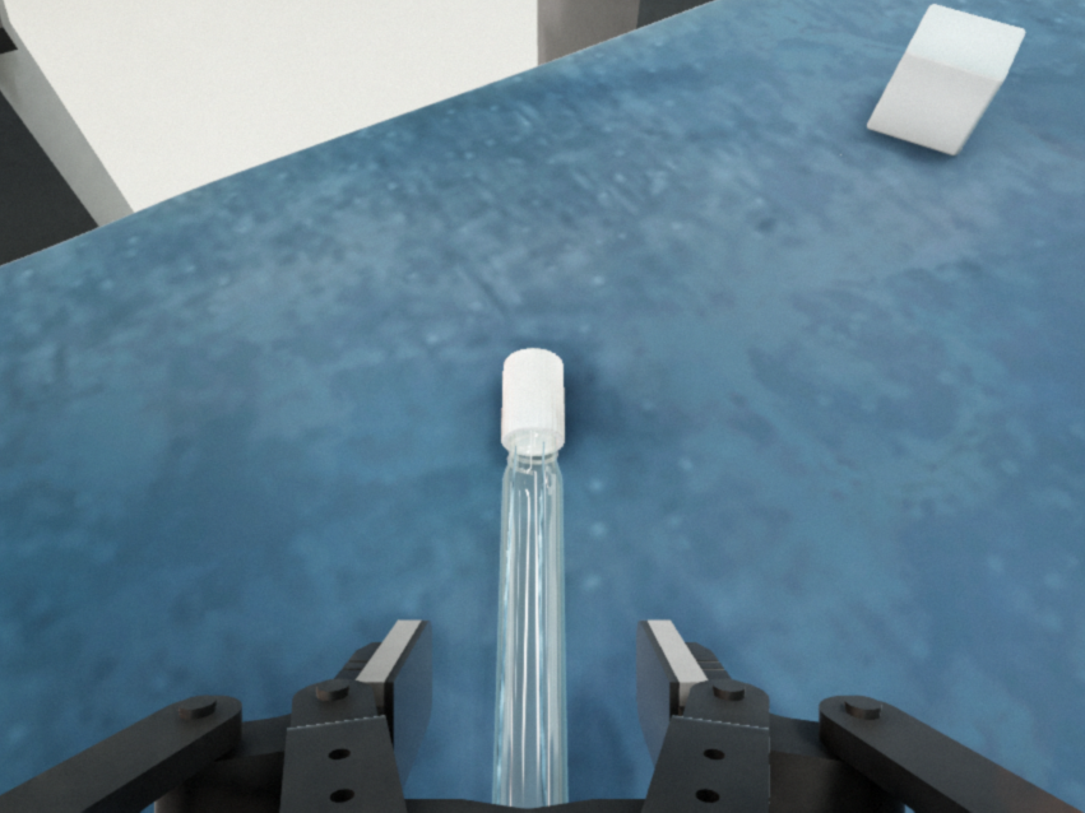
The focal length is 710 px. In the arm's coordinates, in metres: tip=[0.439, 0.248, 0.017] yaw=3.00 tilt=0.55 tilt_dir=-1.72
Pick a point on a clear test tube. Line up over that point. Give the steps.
Clear test tube: at (527, 756)
Where the gripper would land: (534, 687)
Gap right in the image ≈ -0.001 m
Gap up in the image ≈ -0.014 m
Image right, in the arm's axes = (cos(yaw), sin(yaw)) = (cos(3.00), sin(3.00)) = (-0.990, 0.141)
Image up, in the arm's axes = (-sin(yaw), cos(yaw)) = (-0.141, -0.990)
Move = gap right × image right + gap up × image up = -0.001 × (-0.990, 0.141) + (-0.014) × (-0.141, -0.990) = (0.003, 0.014) m
Target = tip + move = (0.439, 0.248) + (0.003, 0.014) = (0.442, 0.262) m
Distance to move = √(0.003² + 0.014²) = 0.014 m
Lined up before the move (within 0.02 m)? 0.014 < 0.02, so yes
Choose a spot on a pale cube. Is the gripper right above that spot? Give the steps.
Pale cube: at (924, 102)
Where the gripper would land: (534, 687)
Gap right in the image ≈ 0.151 m
Gap up in the image ≈ 0.214 m
Image right, in the arm's axes = (cos(yaw), sin(yaw)) = (cos(3.00), sin(3.00)) = (-0.990, 0.141)
Image up, in the arm's axes = (-sin(yaw), cos(yaw)) = (-0.141, -0.990)
Move = gap right × image right + gap up × image up = 0.151 × (-0.990, 0.141) + 0.214 × (-0.141, -0.990) = (-0.180, -0.191) m
Target = tip + move = (0.439, 0.248) + (-0.180, -0.191) = (0.259, 0.057) m
Distance to move = √((-0.180)² + (-0.191)²) = 0.262 m
Lined up (within 0.02 m)? 0.262 ≥ 0.02, so no
